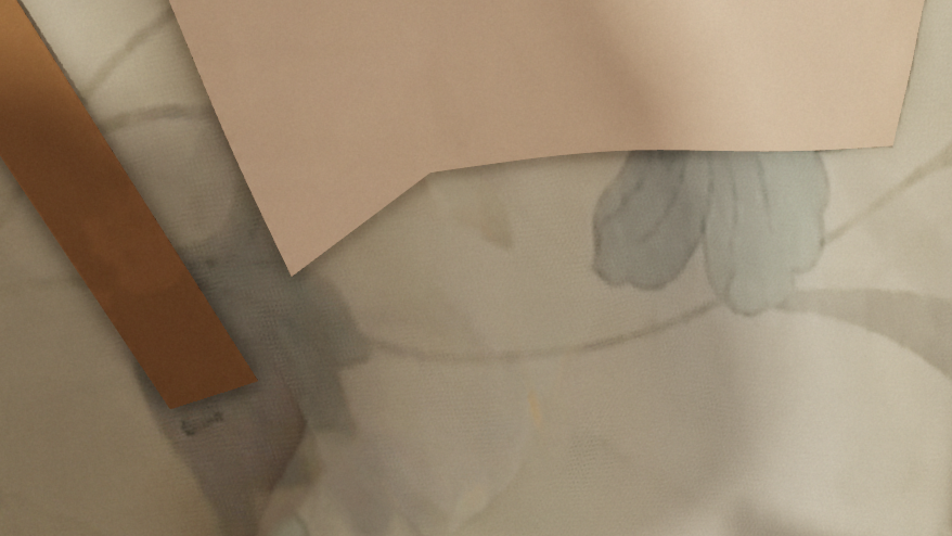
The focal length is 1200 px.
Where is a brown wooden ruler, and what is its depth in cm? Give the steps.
Position in the image: (165, 326)
Endpoints: (9, 169), (89, 116)
Apparent span = sqrt((89 - 9)^2 + (169 - 116)^2) = 96 px
Actual span ≈ 2.4 cm
Distance from the camera = focal length * actual span / apparent span = 1200 * 2.4 / 96 = 30.0 cm
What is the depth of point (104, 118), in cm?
30.8
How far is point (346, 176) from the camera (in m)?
0.324
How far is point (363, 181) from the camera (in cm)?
32.5
